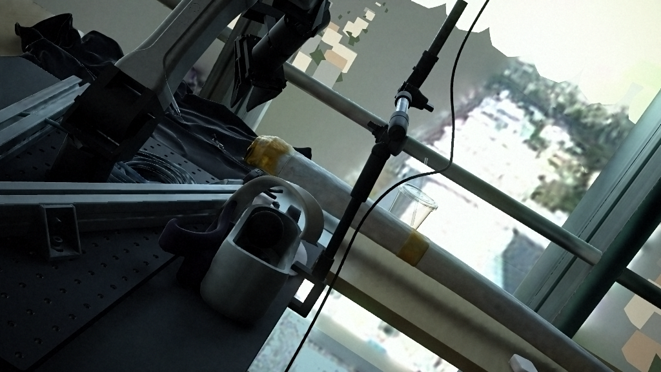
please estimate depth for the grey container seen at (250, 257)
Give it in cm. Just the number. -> 72.3
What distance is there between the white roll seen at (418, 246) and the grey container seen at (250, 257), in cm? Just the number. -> 63.3
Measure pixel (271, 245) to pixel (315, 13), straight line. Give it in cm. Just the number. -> 43.2
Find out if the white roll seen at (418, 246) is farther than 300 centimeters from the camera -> No
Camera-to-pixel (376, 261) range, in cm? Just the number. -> 133.4
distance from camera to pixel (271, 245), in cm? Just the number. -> 85.9
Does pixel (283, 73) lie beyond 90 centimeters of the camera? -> Yes
